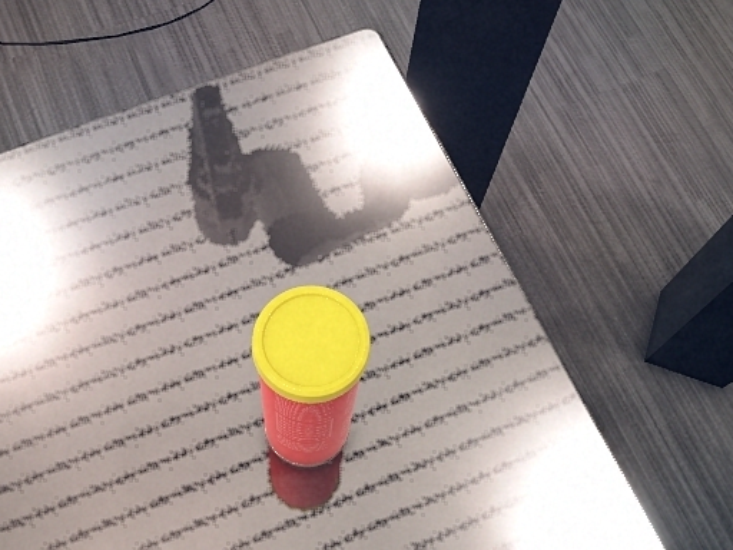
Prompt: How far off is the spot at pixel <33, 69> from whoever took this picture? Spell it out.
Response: One thousand eight hundred thirteen millimetres

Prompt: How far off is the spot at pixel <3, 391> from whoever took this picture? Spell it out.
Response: Seven hundred seventy millimetres

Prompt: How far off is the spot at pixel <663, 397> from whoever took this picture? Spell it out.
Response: One thousand six hundred fifty millimetres

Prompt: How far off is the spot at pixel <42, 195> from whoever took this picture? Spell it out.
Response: Eight hundred thirty-eight millimetres

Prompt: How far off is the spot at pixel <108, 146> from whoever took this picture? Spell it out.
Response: Eight hundred sixty-one millimetres

